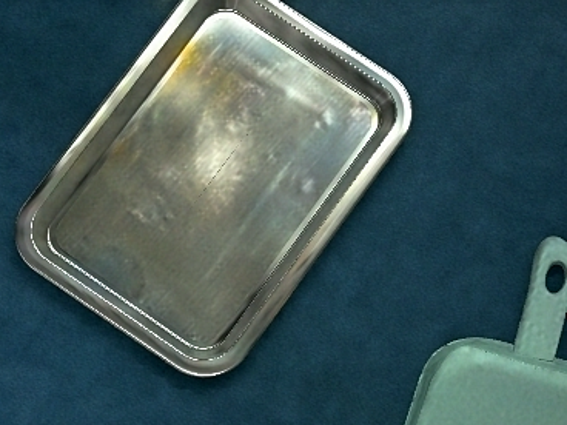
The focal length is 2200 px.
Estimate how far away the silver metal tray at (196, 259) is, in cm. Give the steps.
Real span ≈ 25.5 cm
Edges: (106, 320), (319, 26)
Apparent span = √((319 − 106)² + (320 − 26)²) = 363 px
Distance = focal length × real span ÷ apparent span = 2200 × 25.5 ÷ 363 = 154.5 cm
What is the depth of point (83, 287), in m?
1.480
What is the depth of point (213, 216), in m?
1.504
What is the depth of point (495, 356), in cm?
145.7
